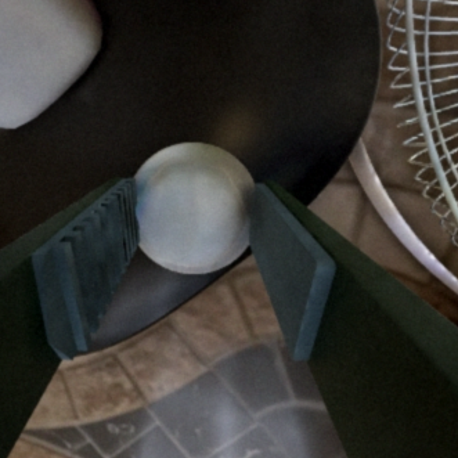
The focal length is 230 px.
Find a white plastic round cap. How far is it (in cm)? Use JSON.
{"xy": [173, 195], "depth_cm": 6.8}
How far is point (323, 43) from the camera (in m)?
0.117
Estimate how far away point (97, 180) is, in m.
0.128
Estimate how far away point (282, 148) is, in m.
0.124
